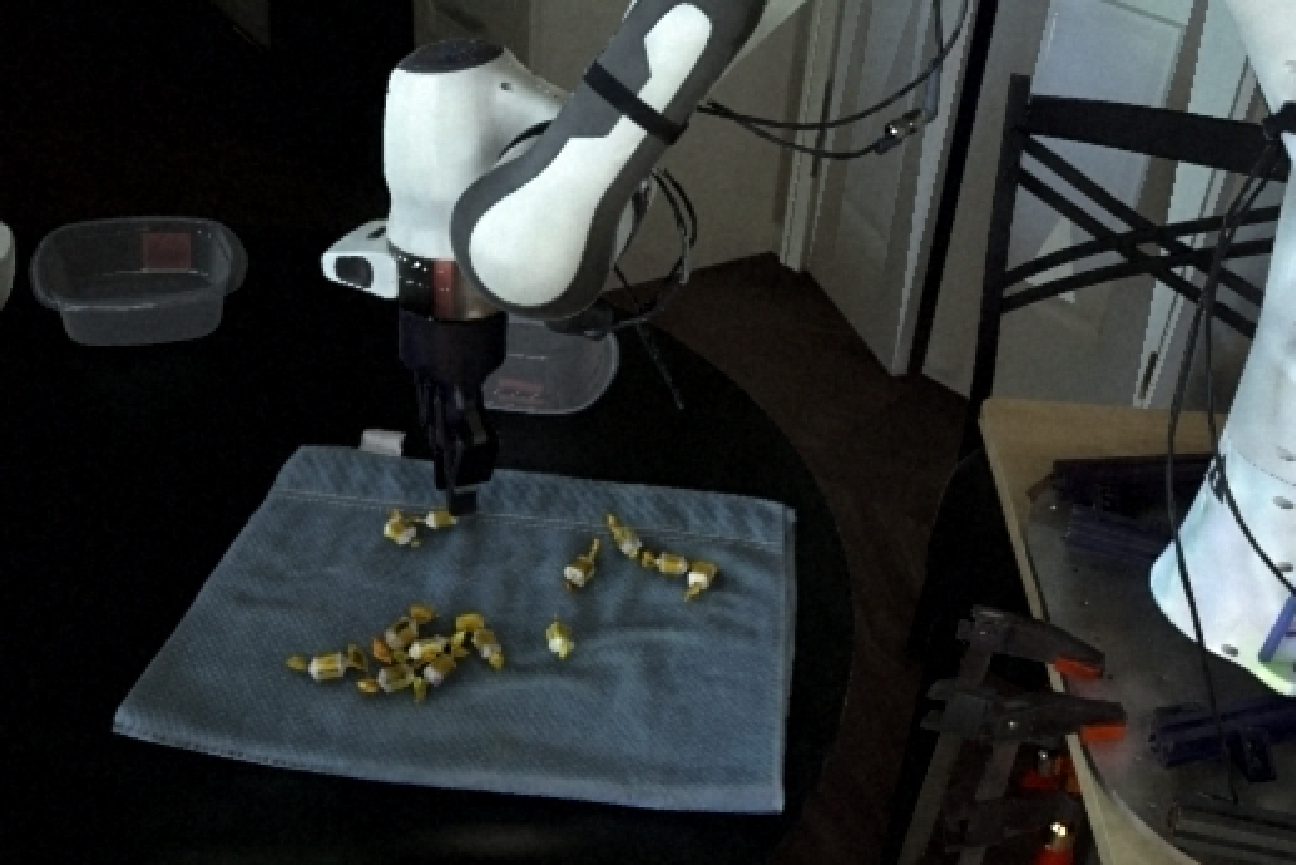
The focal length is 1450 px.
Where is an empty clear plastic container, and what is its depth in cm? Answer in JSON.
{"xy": [136, 272], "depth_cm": 141.2}
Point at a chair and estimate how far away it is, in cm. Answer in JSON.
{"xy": [981, 562], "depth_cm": 163.1}
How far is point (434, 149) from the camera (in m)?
0.920
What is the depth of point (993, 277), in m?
1.844
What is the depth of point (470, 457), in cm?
102.1
